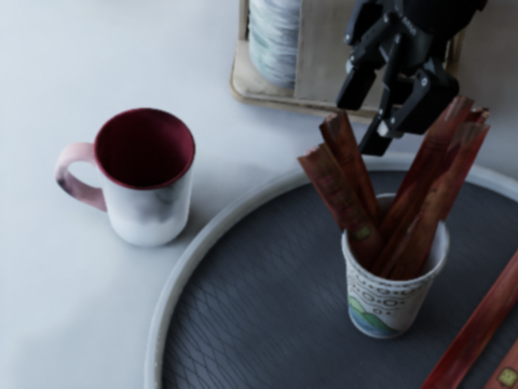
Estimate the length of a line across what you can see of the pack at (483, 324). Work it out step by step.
True size ≈ 2.6 cm
Opposite edges: (470, 315), (494, 332)
Size in pixels = √((494 − 470)² + (332 − 315)²) = 29 px
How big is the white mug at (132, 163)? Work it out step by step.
True size ≈ 11.0 cm
Opposite edges: (97, 135), (188, 209)
Size in pixels = √((188 − 97)² + (209 − 135)²) = 117 px
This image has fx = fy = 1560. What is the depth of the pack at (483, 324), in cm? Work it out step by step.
Distance = focal length × true size ÷ size in pixels = 1560 × 2.6 ÷ 29 = 139.9 cm
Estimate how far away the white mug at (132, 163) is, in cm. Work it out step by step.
Distance = focal length × true size ÷ size in pixels = 1560 × 11.0 ÷ 117 = 146.7 cm
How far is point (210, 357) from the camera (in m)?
1.343
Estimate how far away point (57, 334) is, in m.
1.371
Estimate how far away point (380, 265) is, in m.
1.325
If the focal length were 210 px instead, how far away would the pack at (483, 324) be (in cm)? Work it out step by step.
Distance = focal length × true size ÷ size in pixels = 210 × 2.6 ÷ 29 = 18.8 cm
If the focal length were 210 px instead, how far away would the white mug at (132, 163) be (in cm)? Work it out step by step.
Distance = focal length × true size ÷ size in pixels = 210 × 11.0 ÷ 117 = 19.7 cm
